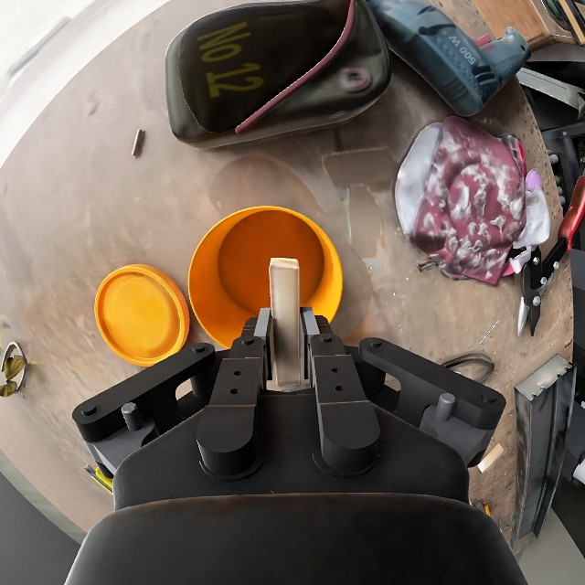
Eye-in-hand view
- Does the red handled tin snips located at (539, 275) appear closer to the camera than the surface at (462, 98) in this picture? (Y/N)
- N
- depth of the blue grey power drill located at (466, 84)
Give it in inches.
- 7.6 inches
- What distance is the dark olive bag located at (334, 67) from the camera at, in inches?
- 7.3 inches
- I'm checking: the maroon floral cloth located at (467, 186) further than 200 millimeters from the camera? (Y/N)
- Y
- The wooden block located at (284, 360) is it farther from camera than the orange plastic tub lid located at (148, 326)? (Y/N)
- N
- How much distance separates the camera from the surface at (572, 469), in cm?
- 46.5 centimeters
